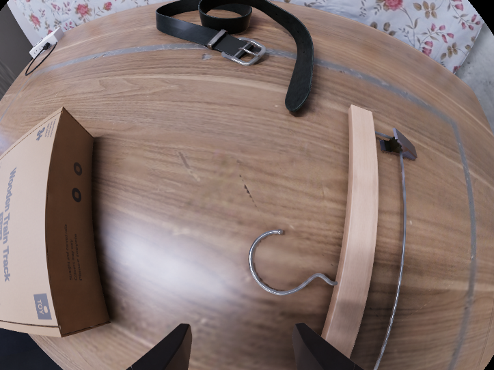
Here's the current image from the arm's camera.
Question: what correction lines the end effector up with the black belt seen at column 214, row 29? horizontal and vertical
Give it in meters.
Answer: 0.038 to the left; 0.283 up

Question: How far must the end effector travel sideways and vertically to aim directly at the cardboard box seen at column 39, row 207? Give it in meters.
Answer: 0.157 to the left; 0.046 up

Question: How far is the light wooden bar seen at column 350, row 308 from the end of the gripper fingers? Give it in meters.
Answer: 0.098

Question: Within 0.04 m, is the end effector aimed at the point at column 202, row 343?
Answer: No.

Question: Before grasping the point at column 441, row 231, what lateral and vertical alignment move is needed? Give it in meters.
Answer: 0.225 to the right; 0.010 up

